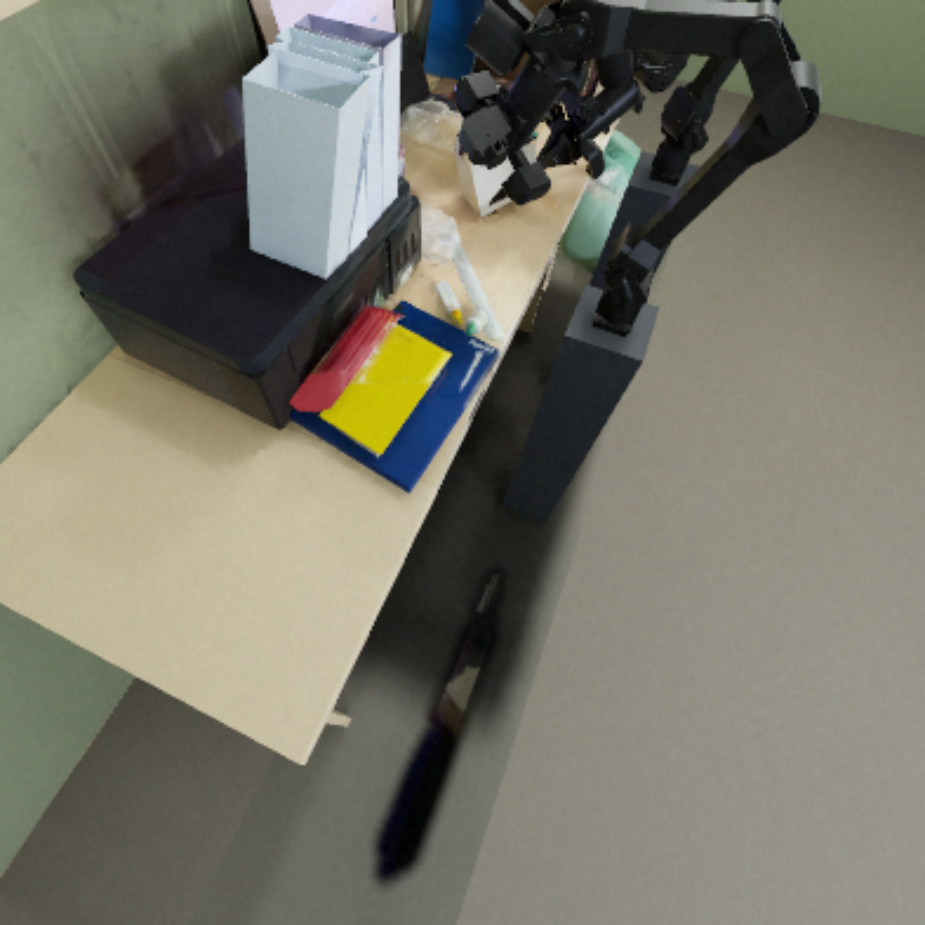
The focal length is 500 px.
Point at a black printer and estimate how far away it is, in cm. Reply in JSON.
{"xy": [224, 335], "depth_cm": 65.2}
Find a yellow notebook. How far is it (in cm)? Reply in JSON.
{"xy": [394, 363], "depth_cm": 78.2}
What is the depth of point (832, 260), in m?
2.095
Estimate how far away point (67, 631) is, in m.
0.625
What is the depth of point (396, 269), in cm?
86.8
